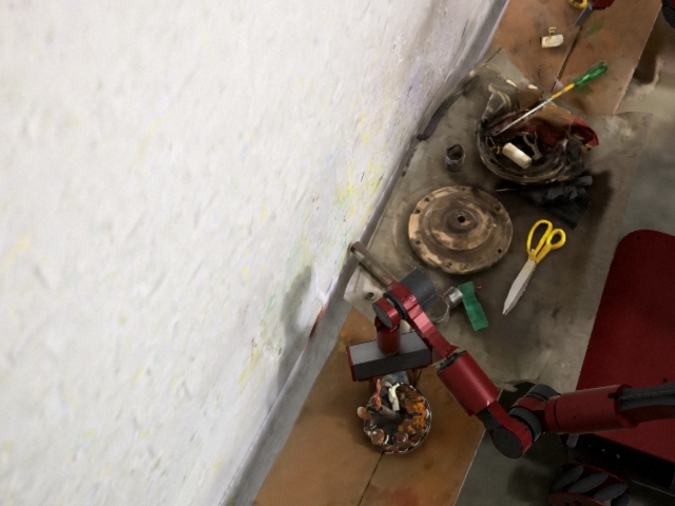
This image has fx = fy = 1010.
Operator: Estimate the distance from the camera to the white capacitor seen at 522,159.
[A] 120 cm
[B] 224 cm
Robot: B
Operator: Estimate the distance from the camera to the spot at 613,346.
[A] 223 cm
[B] 366 cm
Robot: A
Operator: Estimate the distance from the camera to the yellow handled scissors seen at 523,277.
[A] 964 cm
[B] 583 cm
[C] 213 cm
[D] 352 cm
Robot: C
Operator: Estimate the distance from the camera to the brown circular metal cover seen at 483,246.
[A] 1011 cm
[B] 214 cm
[C] 465 cm
Robot: B
